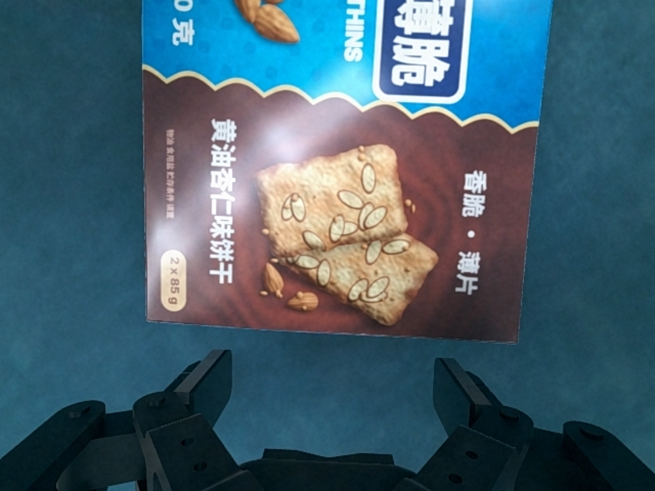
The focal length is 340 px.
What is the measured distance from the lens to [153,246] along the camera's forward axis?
11.8 cm

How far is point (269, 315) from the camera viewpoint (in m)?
0.119

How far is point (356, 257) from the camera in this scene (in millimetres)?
115

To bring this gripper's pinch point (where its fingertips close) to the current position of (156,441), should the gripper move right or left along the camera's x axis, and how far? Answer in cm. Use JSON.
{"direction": "left", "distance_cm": 4.0}

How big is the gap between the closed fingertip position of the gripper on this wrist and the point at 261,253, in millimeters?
65

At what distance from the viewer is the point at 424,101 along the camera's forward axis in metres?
0.110

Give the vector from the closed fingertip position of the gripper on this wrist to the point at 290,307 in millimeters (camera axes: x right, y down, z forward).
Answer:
(-15, -32, -29)

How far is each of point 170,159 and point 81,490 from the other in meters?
0.098

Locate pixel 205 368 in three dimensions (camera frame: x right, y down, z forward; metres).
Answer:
(-0.044, 0.044, 0.121)

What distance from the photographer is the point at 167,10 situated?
4.32 inches

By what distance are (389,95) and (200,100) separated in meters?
0.063

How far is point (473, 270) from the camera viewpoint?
11.4cm

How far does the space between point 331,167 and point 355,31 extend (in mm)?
44

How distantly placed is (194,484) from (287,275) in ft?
0.214

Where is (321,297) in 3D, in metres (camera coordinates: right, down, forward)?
(-0.002, 0.018, 0.117)

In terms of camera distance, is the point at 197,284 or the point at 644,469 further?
the point at 197,284

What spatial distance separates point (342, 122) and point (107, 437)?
0.373 feet

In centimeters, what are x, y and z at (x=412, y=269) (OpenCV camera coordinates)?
(2.9, 0.8, 11.5)

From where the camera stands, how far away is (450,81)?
4.29 inches

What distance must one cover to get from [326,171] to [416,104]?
36 mm

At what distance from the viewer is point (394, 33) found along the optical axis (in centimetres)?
10.8

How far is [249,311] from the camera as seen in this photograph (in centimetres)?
11.9

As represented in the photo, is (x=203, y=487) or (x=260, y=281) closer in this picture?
(x=203, y=487)
